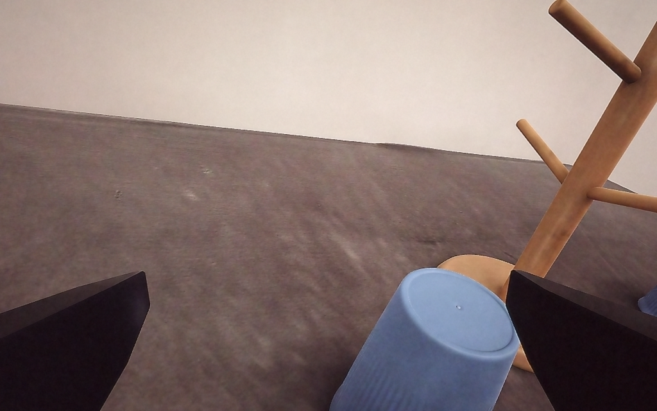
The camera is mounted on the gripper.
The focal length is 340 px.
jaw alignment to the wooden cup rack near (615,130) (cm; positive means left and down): (-20.4, -2.6)
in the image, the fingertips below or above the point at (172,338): above
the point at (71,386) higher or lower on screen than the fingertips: lower
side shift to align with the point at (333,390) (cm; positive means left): -0.4
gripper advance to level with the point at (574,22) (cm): 15.5
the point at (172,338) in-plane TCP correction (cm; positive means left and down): (10.7, 11.1)
